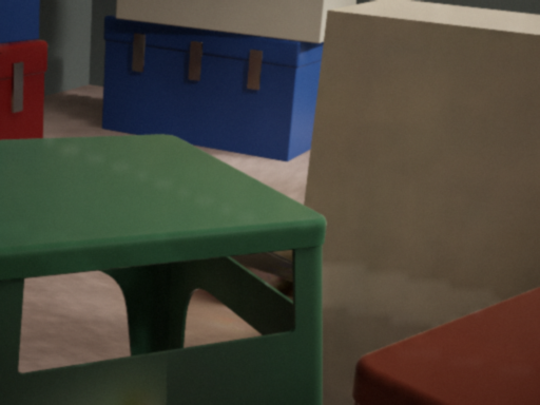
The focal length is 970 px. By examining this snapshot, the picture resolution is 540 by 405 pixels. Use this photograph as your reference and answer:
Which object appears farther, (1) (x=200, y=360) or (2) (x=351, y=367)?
(2) (x=351, y=367)

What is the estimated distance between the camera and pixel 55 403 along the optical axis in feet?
2.43

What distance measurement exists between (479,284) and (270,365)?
417 millimetres

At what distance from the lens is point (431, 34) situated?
1115 mm

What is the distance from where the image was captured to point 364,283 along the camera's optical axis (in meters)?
1.21

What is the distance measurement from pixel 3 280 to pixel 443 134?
0.61 m

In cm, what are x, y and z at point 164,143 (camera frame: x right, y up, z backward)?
(-11.5, 6.3, -105.2)

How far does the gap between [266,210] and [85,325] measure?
940 mm

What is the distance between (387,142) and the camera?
3.813 feet

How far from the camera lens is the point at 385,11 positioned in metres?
1.21

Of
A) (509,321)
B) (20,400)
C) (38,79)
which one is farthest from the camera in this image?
(38,79)

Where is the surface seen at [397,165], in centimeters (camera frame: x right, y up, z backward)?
(15.2, 4.5, -116.5)

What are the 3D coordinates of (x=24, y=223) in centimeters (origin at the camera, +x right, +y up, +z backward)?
(-19.0, -1.6, -75.4)

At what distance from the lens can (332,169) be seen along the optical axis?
3.910 ft

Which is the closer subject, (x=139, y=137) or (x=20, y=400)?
(x=20, y=400)

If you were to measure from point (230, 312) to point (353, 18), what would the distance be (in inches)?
32.07

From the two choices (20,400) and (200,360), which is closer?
(20,400)

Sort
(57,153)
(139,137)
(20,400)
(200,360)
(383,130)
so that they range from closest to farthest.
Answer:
(20,400) → (200,360) → (57,153) → (139,137) → (383,130)

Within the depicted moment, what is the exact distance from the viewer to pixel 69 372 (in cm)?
74.3

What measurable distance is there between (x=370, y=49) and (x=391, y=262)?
26.1cm

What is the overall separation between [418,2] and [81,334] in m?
0.79

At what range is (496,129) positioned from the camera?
1.12 m

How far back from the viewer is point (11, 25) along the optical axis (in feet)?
7.62
